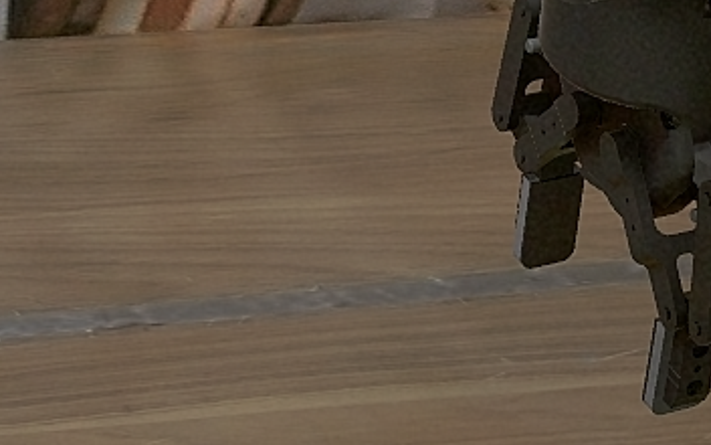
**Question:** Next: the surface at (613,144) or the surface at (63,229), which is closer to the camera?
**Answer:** surface at (613,144)

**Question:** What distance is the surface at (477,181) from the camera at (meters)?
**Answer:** 1.73

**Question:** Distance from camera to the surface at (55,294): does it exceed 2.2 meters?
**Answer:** No.

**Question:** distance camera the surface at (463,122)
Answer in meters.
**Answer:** 1.78

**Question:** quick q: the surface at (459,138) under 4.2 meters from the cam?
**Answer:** Yes.

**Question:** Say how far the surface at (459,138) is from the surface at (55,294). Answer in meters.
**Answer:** 0.27

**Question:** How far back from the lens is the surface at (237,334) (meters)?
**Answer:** 1.60

